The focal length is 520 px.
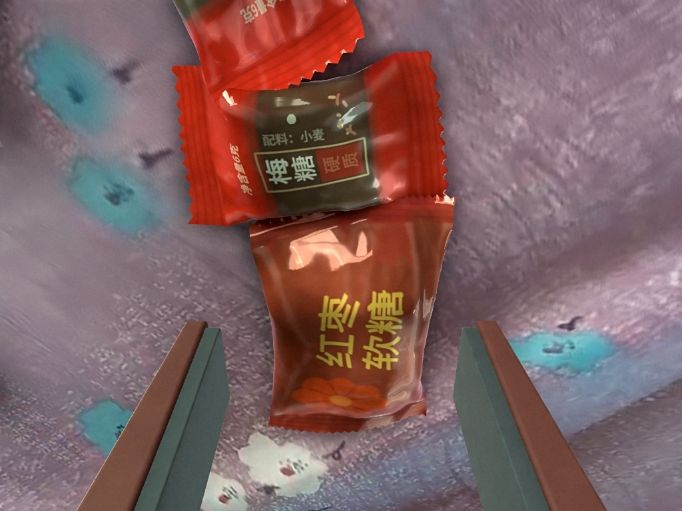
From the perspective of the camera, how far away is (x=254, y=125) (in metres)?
0.109

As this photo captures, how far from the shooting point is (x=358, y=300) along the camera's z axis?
118 mm

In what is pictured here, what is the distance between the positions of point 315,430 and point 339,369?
0.032 metres

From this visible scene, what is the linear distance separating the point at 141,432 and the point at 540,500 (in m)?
0.059

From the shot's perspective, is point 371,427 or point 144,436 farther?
point 371,427

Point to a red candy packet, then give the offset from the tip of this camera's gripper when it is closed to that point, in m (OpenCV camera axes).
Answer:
(350, 126), offset (0.002, -0.050, -0.001)

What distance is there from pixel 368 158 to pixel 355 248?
0.021 m

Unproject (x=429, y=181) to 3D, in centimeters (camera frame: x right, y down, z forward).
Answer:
(2.1, -1.8, 12.3)

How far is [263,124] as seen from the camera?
10.9cm

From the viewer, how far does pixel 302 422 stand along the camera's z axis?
0.151 m

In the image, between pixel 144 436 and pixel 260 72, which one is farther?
pixel 260 72

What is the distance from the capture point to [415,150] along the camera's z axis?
12.0cm

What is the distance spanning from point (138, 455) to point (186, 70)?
0.269 feet

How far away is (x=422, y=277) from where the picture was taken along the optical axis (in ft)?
0.391

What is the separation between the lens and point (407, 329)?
12.1cm

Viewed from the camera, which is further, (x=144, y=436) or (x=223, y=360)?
(x=223, y=360)

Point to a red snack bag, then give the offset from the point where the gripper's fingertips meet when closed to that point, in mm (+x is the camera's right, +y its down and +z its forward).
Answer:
[349,335], offset (2, -3, 10)

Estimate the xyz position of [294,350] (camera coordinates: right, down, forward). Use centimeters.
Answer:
(-1.2, 2.4, 13.1)

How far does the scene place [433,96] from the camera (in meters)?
0.115
